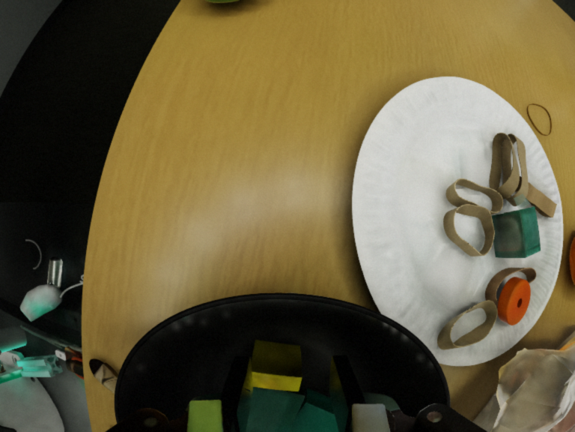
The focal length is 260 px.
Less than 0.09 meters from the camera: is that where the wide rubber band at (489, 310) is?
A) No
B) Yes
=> A)
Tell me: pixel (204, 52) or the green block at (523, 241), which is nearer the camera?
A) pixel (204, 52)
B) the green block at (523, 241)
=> B)
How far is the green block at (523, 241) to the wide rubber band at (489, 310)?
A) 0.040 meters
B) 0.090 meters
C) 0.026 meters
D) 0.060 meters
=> D)
